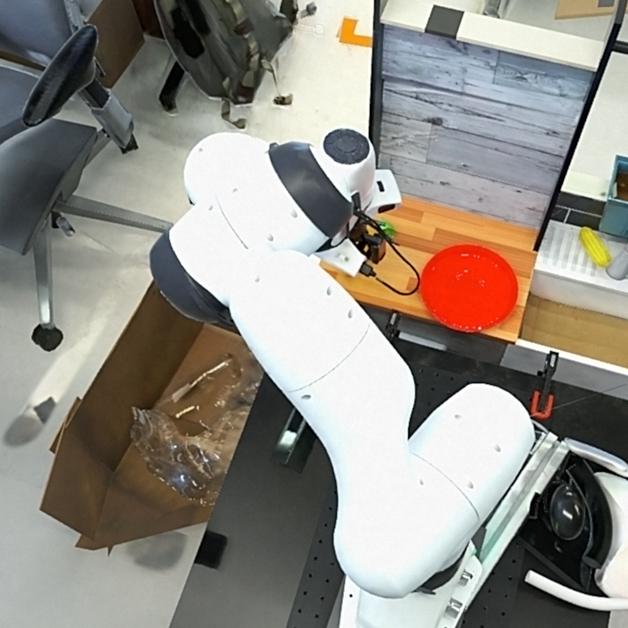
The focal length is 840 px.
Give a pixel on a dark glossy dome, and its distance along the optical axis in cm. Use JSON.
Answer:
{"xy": [565, 523], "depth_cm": 115.5}

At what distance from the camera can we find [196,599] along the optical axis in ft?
3.97

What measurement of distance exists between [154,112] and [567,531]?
185.1 centimetres

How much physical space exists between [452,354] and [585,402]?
0.22m

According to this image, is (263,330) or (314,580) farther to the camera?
(314,580)

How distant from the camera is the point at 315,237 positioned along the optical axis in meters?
0.82

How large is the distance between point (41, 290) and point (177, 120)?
699 millimetres

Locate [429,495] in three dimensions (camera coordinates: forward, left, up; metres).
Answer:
(0.803, -0.112, -0.176)

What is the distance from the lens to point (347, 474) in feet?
2.65

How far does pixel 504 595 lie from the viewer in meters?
1.18

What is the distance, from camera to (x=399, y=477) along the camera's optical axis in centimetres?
78.7

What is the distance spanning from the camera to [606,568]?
1.12 meters

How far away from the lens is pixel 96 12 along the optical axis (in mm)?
2382

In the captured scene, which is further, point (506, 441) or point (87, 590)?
point (87, 590)

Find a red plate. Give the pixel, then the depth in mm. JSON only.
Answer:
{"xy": [485, 285], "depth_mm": 1563}

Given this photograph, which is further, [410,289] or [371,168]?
[410,289]

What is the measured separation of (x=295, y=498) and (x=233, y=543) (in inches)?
4.39

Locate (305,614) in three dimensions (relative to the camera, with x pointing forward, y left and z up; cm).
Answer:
(118.0, 1.3, -42.5)

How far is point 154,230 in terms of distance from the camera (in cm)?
223.5
